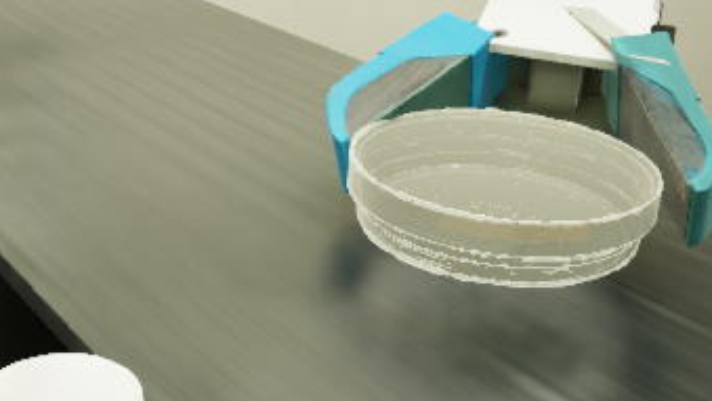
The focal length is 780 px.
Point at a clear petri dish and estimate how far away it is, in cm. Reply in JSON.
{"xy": [528, 179], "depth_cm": 24.0}
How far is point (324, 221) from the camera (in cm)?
29.0
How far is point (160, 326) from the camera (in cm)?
22.4
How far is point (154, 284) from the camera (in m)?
0.243
